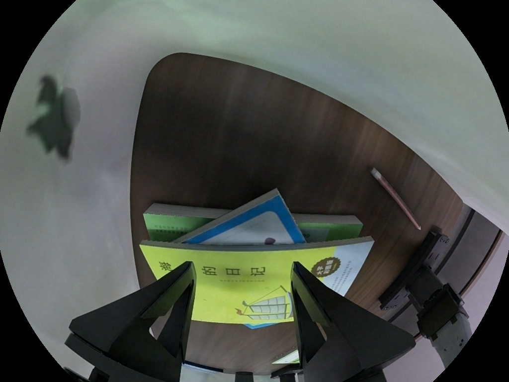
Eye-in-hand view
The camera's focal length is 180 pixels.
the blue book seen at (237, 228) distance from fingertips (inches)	2
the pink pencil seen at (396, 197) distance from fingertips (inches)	8
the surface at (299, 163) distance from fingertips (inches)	4
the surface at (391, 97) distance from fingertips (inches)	5
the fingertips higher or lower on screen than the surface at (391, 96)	lower
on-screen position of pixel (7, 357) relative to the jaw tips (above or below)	below
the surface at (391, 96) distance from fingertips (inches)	5
